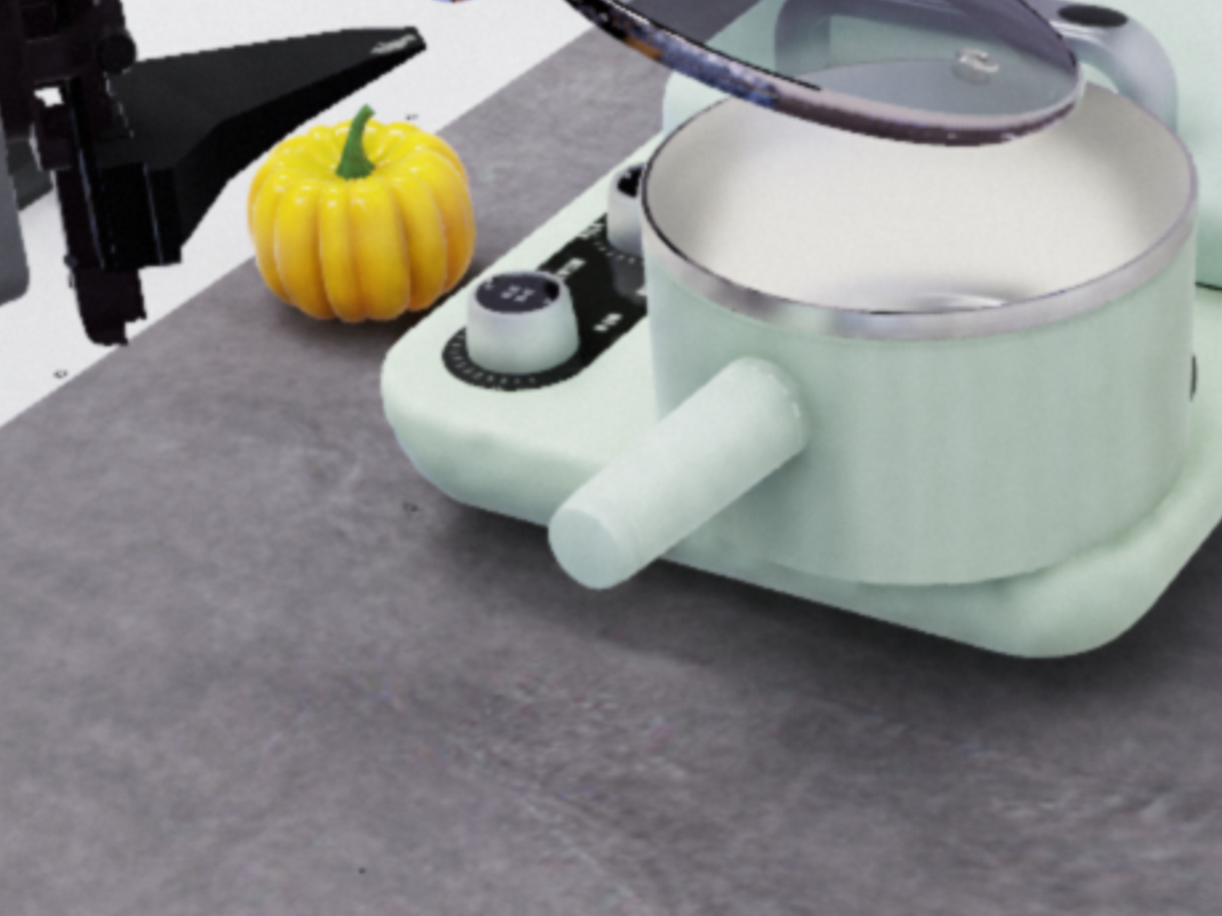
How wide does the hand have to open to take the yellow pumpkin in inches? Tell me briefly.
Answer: Maybe 3.1 inches.
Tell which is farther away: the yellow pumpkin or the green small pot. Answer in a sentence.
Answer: The yellow pumpkin lies farther out.
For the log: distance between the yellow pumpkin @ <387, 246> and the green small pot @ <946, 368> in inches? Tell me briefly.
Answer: About 12.7 inches, straight-line.
